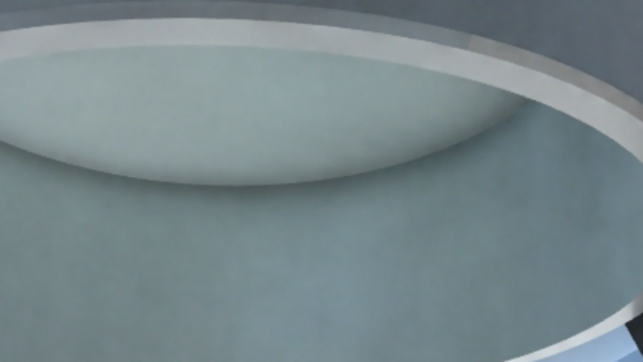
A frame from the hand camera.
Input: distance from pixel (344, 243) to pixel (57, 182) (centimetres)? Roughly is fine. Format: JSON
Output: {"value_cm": 3}
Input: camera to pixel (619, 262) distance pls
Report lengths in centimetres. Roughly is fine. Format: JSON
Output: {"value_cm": 8}
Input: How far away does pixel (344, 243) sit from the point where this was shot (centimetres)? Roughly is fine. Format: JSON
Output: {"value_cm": 11}
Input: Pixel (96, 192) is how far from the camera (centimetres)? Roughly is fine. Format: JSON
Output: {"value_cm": 11}
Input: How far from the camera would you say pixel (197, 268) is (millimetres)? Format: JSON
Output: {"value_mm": 111}
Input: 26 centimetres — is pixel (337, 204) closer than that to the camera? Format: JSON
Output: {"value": true}
